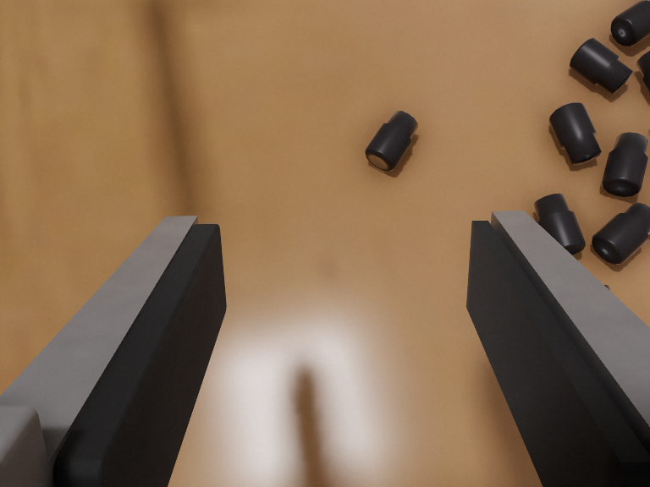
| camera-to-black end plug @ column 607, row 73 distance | 14.6 cm |
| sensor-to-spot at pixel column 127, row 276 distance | 6.4 cm |
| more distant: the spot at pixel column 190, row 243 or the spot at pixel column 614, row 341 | The spot at pixel column 190, row 243 |
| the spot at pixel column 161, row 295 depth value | 6.1 cm |
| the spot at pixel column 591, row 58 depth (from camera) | 14.7 cm |
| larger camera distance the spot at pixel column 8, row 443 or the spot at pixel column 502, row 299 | The spot at pixel column 502, row 299 |
